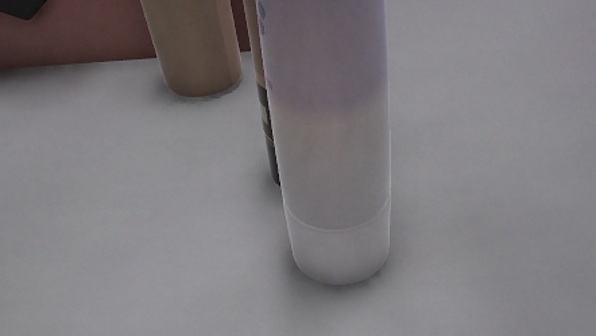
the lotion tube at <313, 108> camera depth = 97 mm
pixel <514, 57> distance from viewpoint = 206 mm
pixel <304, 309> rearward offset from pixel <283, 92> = 29 mm
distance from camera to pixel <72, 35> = 229 mm
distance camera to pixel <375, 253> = 126 mm
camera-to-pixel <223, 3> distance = 189 mm
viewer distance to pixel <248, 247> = 143 mm
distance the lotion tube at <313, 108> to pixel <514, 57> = 141 mm
